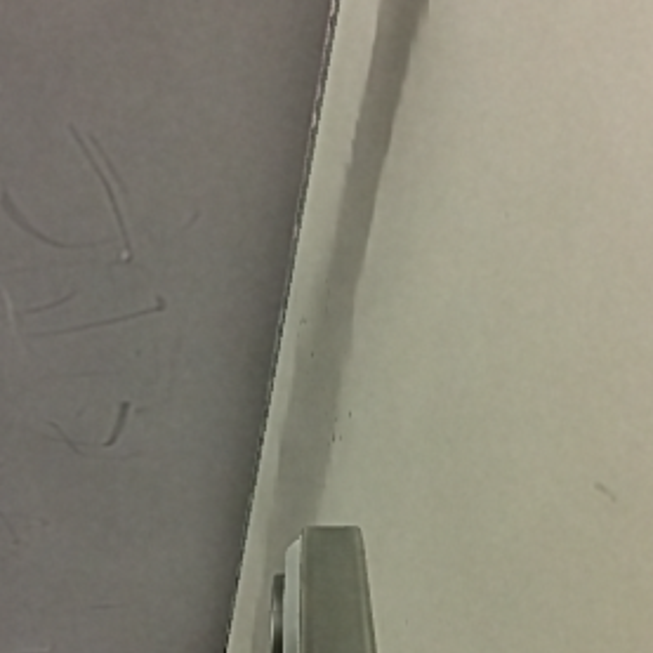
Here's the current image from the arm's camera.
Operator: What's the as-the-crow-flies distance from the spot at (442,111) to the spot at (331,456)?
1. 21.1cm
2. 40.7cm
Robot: 1. 21.1cm
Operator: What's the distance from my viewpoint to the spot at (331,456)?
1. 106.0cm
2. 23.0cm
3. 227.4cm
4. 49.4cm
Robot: 4. 49.4cm
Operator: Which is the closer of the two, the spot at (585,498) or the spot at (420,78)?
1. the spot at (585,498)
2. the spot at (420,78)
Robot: 1. the spot at (585,498)
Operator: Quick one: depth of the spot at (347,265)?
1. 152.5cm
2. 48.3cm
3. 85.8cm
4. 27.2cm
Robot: 2. 48.3cm
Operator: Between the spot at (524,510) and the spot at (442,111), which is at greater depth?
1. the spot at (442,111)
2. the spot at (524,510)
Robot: 1. the spot at (442,111)
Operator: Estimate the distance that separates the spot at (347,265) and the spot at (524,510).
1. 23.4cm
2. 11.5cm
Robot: 1. 23.4cm
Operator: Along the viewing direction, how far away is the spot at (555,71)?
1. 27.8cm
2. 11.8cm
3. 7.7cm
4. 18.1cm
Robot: 1. 27.8cm
